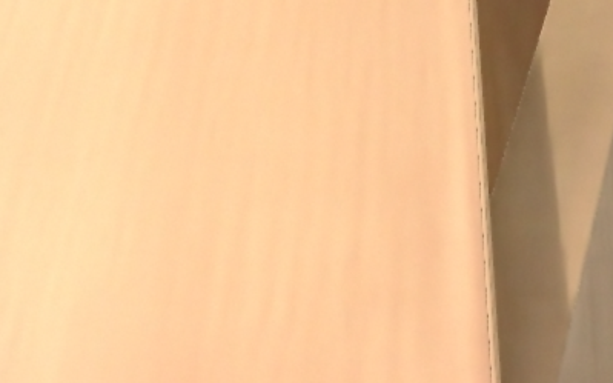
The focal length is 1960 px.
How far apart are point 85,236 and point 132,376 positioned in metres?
0.036

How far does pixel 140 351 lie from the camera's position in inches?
10.68

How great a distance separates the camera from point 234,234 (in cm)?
29.2

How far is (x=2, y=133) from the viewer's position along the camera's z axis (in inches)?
12.80

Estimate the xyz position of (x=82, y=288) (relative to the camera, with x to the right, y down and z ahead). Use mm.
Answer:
(-33, 14, 286)

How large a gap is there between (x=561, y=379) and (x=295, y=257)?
1.71 inches

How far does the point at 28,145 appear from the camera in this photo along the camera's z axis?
0.321m

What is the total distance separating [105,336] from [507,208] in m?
0.079

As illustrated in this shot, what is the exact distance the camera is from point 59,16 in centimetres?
35.6

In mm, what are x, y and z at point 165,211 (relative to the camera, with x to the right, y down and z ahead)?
(-22, 3, 299)

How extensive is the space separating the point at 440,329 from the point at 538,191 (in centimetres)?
6.5

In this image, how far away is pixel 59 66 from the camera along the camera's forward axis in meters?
0.341

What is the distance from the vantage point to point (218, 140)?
0.314m

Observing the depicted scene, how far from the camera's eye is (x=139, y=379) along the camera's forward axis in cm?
26.6

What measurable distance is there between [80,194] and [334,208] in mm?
41

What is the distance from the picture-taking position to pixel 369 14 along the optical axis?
341 millimetres

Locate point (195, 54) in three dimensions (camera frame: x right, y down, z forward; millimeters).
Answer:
(-19, -23, 338)
